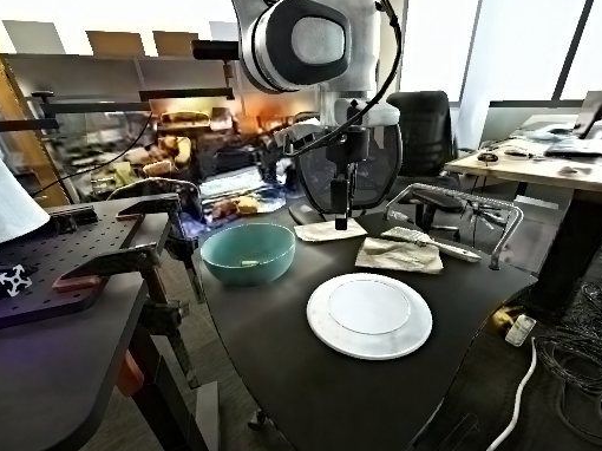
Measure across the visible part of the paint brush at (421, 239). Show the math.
Actual span ≈ 20.1 cm
Edge pixels: (388, 230), (481, 257)
Apparent span = √((481 - 388)² + (257 - 230)²) = 97 px
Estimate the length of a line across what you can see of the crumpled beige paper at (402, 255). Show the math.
Actual span ≈ 15.9 cm
Edge pixels: (359, 251), (441, 259)
Apparent span = √((441 - 359)² + (259 - 251)²) = 82 px
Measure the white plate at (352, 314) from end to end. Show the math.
Actual span ≈ 18.7 cm
Edge pixels: (306, 316), (431, 316)
Apparent span = 431 - 306 = 125 px
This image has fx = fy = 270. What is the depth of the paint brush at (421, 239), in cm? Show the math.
Distance from the camera = focal length × actual span / apparent span = 270 × 20.1 / 97 = 55.9 cm
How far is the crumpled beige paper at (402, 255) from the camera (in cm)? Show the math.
Distance from the camera = focal length × actual span / apparent span = 270 × 15.9 / 82 = 52.4 cm
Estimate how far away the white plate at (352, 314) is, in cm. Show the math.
Distance from the camera = focal length × actual span / apparent span = 270 × 18.7 / 125 = 40.4 cm
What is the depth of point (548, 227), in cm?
120.1
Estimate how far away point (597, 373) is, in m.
1.066
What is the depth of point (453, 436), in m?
0.801
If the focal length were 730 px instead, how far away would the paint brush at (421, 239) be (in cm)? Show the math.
Distance from the camera = focal length × actual span / apparent span = 730 × 20.1 / 97 = 151.3 cm
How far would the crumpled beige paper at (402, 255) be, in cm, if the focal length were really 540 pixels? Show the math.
Distance from the camera = focal length × actual span / apparent span = 540 × 15.9 / 82 = 104.7 cm
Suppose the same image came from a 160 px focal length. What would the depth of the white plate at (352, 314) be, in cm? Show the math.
Distance from the camera = focal length × actual span / apparent span = 160 × 18.7 / 125 = 23.9 cm
